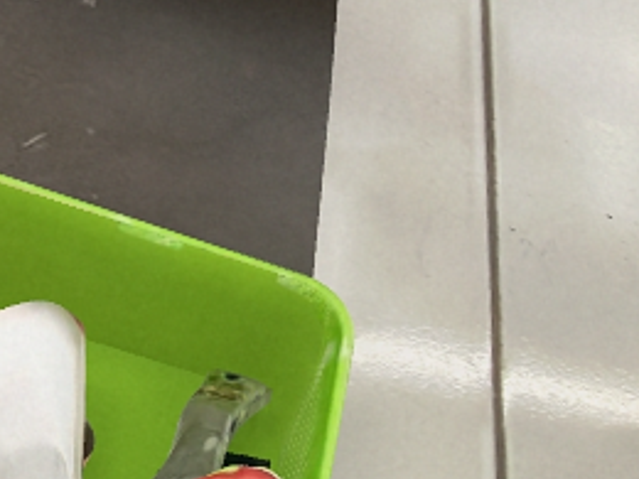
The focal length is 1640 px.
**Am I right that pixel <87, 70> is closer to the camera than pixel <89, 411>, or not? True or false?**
False

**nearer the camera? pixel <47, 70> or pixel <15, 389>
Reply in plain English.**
It's pixel <15, 389>.

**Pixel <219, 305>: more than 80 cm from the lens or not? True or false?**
False

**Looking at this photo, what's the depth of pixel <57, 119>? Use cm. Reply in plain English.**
Close to 53.5 cm.

